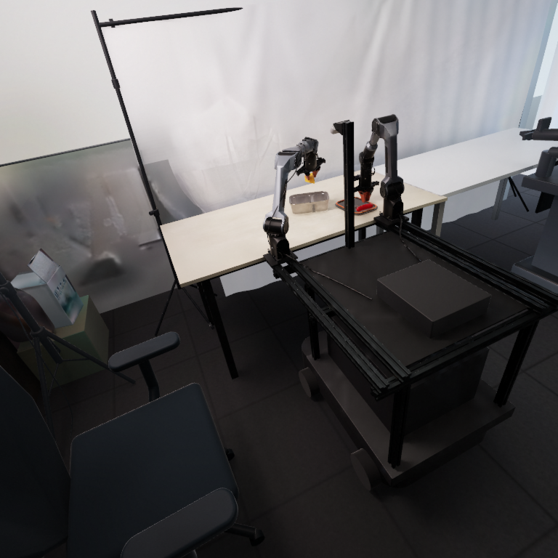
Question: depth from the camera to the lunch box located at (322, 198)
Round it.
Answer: Measured from the camera, the lunch box located at (322, 198) is 1.9 m away.

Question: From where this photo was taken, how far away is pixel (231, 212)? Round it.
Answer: The distance from the camera to pixel (231, 212) comes out to 2.0 m.

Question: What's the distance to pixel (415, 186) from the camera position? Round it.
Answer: Judging by eye, pixel (415, 186) is 1.9 m from the camera.

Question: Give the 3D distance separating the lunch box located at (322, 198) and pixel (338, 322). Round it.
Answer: distance from the lunch box located at (322, 198) to pixel (338, 322) is roughly 0.8 m

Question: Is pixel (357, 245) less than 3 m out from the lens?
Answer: Yes

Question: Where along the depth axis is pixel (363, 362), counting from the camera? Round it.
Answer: Along the camera's viewing axis, pixel (363, 362) is 0.9 m out.

